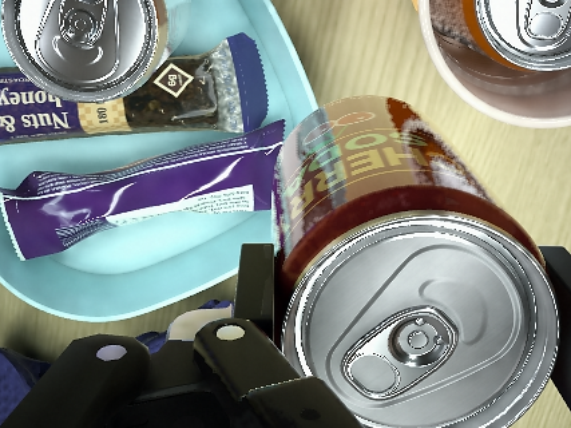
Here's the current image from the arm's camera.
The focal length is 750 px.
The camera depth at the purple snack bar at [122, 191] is 35.2 cm.
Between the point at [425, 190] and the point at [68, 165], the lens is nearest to the point at [425, 190].
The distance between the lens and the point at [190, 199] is 35.5 cm.
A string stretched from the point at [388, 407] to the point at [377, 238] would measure 3.7 cm.
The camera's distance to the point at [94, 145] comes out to 37.5 cm.
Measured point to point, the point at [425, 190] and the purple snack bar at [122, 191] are 23.4 cm apart.
